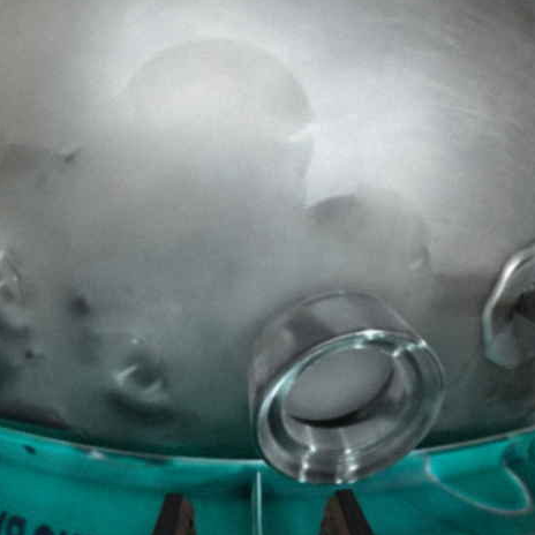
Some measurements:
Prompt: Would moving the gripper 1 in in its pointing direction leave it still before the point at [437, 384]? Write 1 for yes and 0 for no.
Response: 1

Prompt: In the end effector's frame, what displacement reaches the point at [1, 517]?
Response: left 4.4 in, down 1.9 in and forward 1.0 in

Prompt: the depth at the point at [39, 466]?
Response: approximately 5.7 in

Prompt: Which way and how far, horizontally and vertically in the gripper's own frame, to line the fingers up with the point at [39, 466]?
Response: left 4.3 in and down 1.7 in

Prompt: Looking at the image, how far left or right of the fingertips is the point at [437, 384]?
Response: right 2.7 in

